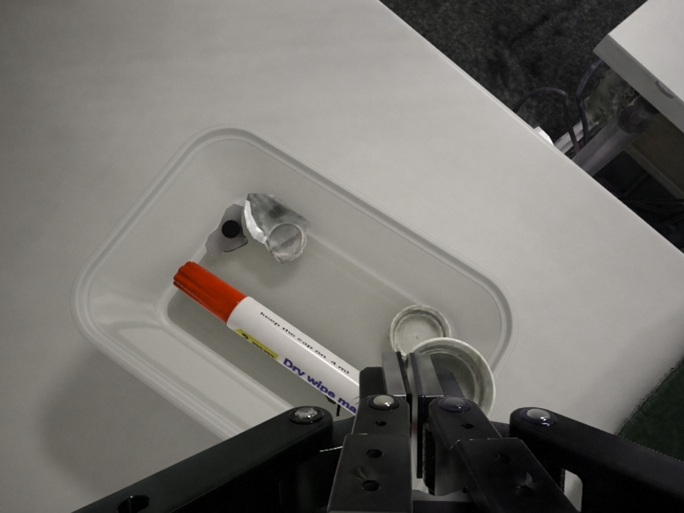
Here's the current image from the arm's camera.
(1) If I drew a straight line from the marker seen at (338,385) to the grey packaging scrap seen at (269,223), how long would it be, in cm? No need to be exact. Number only.
Solution: 9
(2) If I drew a straight line from point (462,76) to point (609,103), how long would it be, in cm? No need to be exact. Number only.
Solution: 54
(3) If I drew a straight line from point (542,225) to point (648,11), how long would it be, in cm? No need to be exact. Number only.
Solution: 36
(4) If I drew a straight line from point (224,0) to point (351,6), how long would it be, in cm? No need to be exact. Number only.
Solution: 8
(5) Is the distance from the camera to point (224,0) smaller than the distance from the camera to point (542,225)? True or false?
Solution: false
(6) Depth estimate for the grey packaging scrap seen at (269,223), please. Answer in cm. No need to be exact. Number only.
Solution: 25
(7) what depth is the marker seen at (338,385) at
Answer in cm. No need to be exact. Number only.
Solution: 22
(8) Which is the more distant of point (648,11) and point (462,76)?
Solution: point (648,11)
